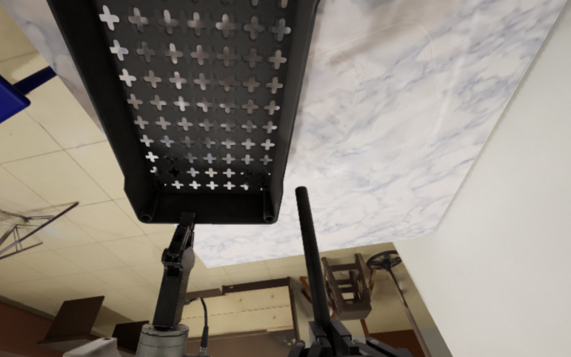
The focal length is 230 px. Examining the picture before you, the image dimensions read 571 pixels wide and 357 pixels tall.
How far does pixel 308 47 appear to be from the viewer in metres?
0.205

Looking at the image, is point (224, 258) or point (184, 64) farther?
point (224, 258)

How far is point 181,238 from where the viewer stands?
0.957ft

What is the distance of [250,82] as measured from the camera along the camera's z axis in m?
0.313

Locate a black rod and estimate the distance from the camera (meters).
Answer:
(301,192), 0.223 meters

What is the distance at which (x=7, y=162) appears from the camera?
1.042 meters

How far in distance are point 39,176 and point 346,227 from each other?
1.658 metres

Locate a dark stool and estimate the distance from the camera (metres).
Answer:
[342,307], 1.878 metres

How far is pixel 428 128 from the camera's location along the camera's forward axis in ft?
1.359

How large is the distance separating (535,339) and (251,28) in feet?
2.155

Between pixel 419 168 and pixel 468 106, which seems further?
pixel 419 168

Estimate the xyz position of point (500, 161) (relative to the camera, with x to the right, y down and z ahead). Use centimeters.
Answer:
(35.2, -2.8, 44.8)

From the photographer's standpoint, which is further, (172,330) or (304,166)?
(304,166)

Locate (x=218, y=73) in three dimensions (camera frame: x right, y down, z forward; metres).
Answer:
(-0.078, -0.114, 0.247)

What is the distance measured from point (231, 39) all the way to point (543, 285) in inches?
22.51

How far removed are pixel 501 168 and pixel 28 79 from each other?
1.140 m

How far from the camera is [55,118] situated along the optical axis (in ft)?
3.105

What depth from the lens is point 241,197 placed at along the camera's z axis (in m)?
0.369

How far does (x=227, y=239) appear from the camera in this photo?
1.819ft
